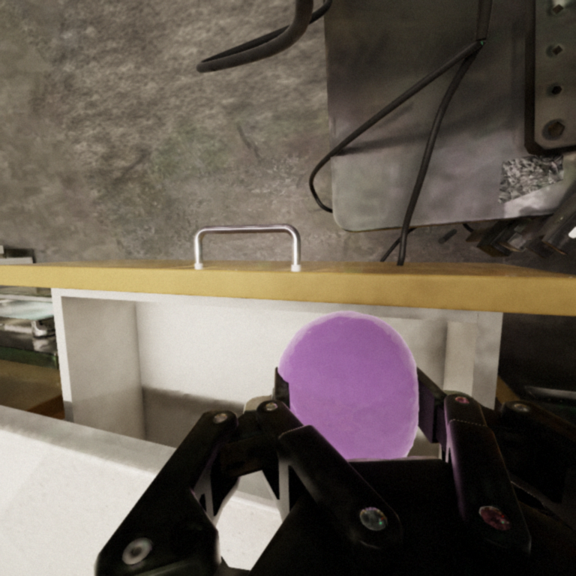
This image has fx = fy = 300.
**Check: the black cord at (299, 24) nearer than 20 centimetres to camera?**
Yes.

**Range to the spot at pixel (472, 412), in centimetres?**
10.7

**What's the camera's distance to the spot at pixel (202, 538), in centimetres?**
6.5

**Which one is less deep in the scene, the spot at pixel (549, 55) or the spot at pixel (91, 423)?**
spot at pixel (549, 55)

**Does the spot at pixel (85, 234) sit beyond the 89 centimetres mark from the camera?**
Yes.

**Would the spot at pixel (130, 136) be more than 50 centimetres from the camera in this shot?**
Yes.

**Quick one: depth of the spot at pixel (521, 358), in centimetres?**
35.0

